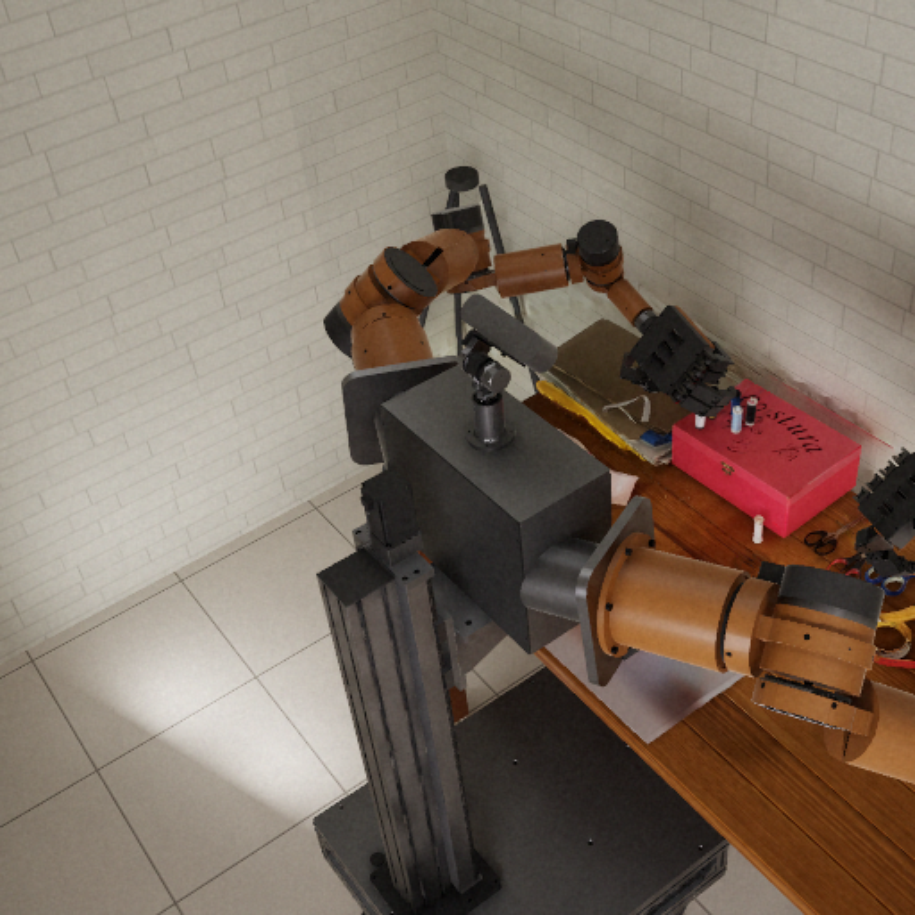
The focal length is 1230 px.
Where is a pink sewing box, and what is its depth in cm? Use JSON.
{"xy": [799, 451], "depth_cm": 238.0}
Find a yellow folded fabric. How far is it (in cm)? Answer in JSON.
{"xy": [576, 408], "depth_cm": 266.9}
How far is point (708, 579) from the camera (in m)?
1.543
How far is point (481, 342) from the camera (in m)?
1.662
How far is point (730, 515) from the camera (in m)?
2.417
